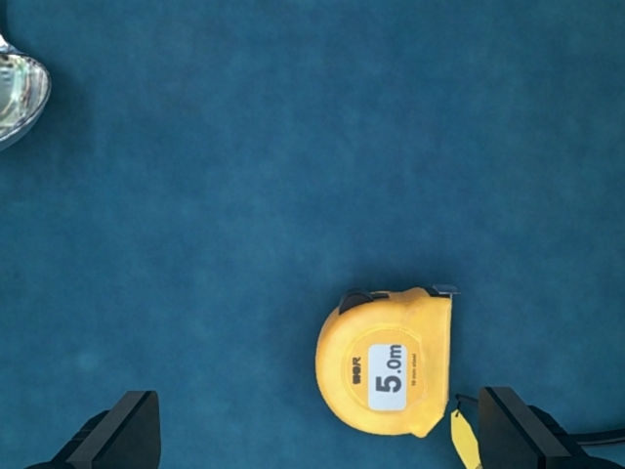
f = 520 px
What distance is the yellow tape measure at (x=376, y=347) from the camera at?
Roughly 23.4 cm.
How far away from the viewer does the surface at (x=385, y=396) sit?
Roughly 23.6 cm.
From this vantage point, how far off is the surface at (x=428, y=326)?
Roughly 23.2 cm.
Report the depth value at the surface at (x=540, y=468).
Roughly 10.2 cm.
